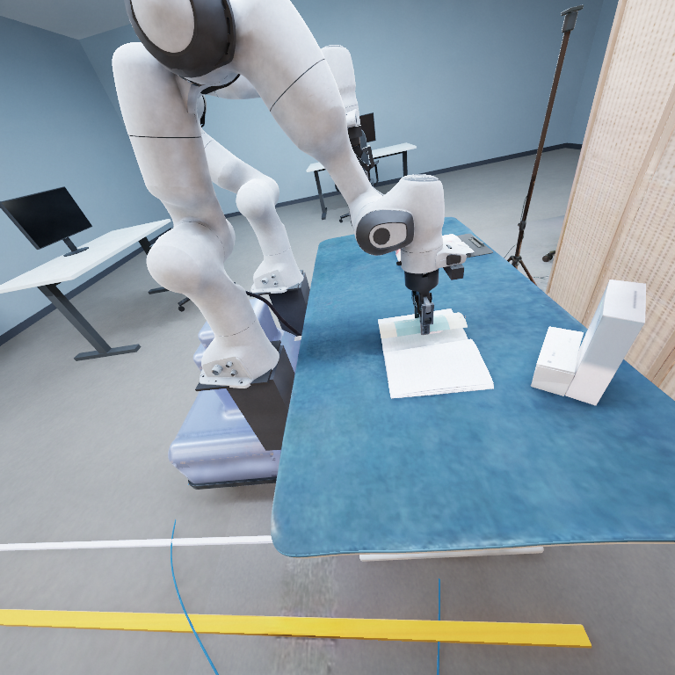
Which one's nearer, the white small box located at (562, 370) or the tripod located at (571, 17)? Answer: the white small box
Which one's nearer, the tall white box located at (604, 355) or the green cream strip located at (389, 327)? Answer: the tall white box
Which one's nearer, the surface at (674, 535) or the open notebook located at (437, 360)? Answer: the surface at (674, 535)
